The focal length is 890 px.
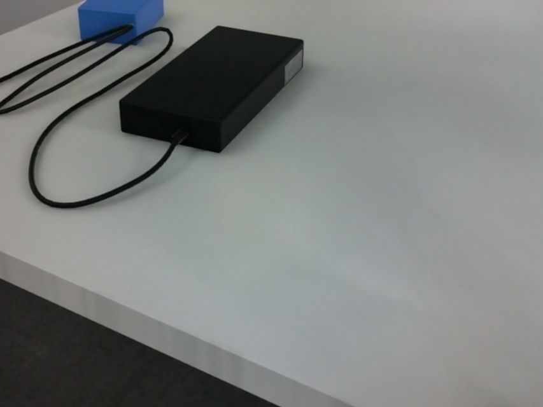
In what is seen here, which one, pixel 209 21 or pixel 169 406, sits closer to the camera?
pixel 209 21

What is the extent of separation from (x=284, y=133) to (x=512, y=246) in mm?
216

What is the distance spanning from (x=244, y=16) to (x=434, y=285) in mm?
491

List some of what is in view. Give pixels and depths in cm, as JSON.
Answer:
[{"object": "laptop charger", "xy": [216, 81], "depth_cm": 73.4}]

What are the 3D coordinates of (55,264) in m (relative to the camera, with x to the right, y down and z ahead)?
(-0.138, 0.039, 0.561)

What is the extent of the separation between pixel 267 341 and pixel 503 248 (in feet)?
0.603

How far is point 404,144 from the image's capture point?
70.9cm

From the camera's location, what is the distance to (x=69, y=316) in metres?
1.685

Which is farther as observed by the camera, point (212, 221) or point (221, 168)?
point (221, 168)

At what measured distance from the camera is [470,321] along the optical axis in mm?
523

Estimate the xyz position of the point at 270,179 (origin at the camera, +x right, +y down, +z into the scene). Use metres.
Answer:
(-0.001, -0.018, 0.658)

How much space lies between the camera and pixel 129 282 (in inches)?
21.54

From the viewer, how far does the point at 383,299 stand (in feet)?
1.766

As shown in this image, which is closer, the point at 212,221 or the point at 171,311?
the point at 171,311

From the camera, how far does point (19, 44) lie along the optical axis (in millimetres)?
872

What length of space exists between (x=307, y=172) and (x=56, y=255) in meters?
0.201

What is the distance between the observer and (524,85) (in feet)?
2.665

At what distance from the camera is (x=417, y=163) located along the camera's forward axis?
2.244 feet
